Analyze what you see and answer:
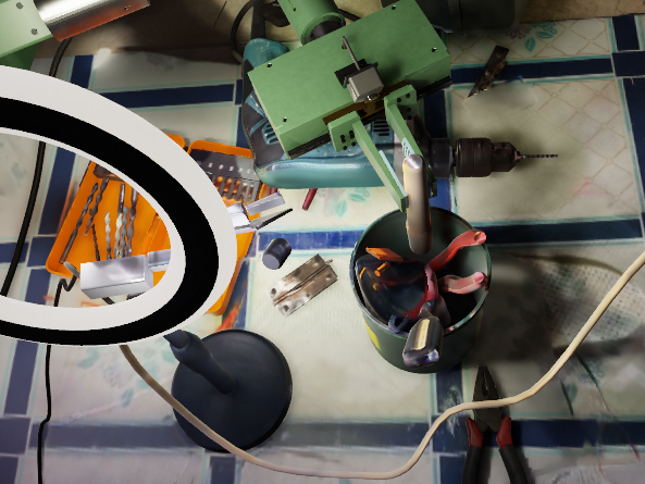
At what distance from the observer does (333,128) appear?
1.899 ft

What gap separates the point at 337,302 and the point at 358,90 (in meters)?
0.278

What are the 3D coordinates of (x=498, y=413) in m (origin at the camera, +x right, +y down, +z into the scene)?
(0.166, 0.162, 0.682)

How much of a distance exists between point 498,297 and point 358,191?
0.194m

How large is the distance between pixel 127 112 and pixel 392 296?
0.339 metres

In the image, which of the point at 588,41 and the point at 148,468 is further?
the point at 588,41

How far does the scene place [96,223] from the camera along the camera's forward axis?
2.769ft

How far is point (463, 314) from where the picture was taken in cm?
73.6

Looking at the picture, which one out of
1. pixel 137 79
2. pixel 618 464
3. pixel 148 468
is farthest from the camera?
pixel 137 79

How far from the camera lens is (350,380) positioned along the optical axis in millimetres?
730

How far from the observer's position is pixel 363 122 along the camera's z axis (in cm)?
61.0

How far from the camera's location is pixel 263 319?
77.0 cm

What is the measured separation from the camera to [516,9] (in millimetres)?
818

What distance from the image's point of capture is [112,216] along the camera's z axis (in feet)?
2.769

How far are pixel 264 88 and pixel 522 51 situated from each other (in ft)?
1.291

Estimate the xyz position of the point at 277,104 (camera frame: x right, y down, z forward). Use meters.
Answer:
(-0.036, -0.111, 0.591)

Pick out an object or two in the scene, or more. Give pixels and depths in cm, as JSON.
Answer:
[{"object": "black drill cord", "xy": [40, 147], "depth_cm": 84.9}, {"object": "orange drill bit case", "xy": [108, 202], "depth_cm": 85.3}, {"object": "beige cylindrical bar", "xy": [420, 202], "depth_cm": 56.3}]

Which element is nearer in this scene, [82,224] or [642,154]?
[642,154]
